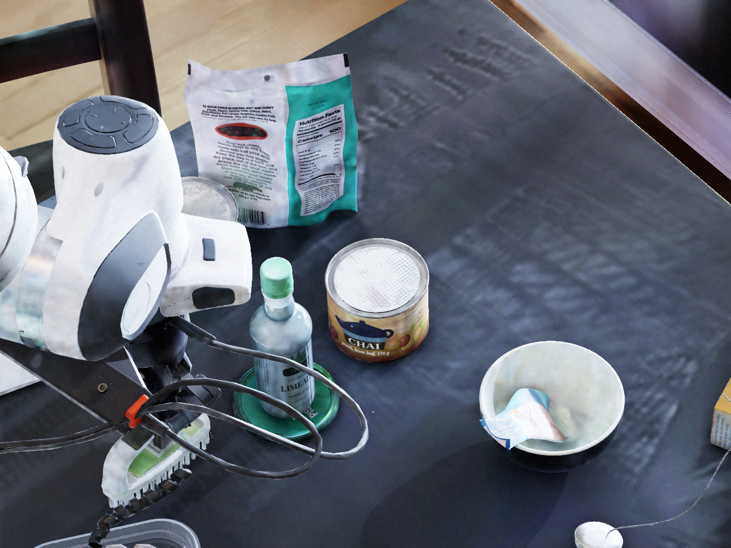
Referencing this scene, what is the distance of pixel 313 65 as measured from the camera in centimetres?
219.0

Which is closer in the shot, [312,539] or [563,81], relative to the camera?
[312,539]

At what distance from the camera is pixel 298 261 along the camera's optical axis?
231.2cm

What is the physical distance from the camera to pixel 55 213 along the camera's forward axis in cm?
180.4

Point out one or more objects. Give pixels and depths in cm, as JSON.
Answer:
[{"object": "wrapped packet", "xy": [521, 419], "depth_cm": 212.0}]

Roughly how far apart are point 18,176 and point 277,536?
0.612 meters

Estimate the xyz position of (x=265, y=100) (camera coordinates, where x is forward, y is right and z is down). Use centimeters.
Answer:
(220.1, -8.3, -14.3)

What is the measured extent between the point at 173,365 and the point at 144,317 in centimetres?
15.6

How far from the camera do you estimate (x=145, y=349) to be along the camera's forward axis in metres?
1.961

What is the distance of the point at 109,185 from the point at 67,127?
0.174 feet

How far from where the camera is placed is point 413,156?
7.837 ft

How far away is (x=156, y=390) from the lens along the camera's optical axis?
2.023m

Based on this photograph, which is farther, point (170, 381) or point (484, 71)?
point (484, 71)

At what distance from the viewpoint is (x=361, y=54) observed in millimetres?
2475

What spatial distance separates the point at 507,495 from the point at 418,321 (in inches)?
6.83

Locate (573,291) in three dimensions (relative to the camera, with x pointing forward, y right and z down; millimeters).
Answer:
(2280, 177, 15)

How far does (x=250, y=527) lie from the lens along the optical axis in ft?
6.989

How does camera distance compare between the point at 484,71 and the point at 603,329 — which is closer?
the point at 603,329
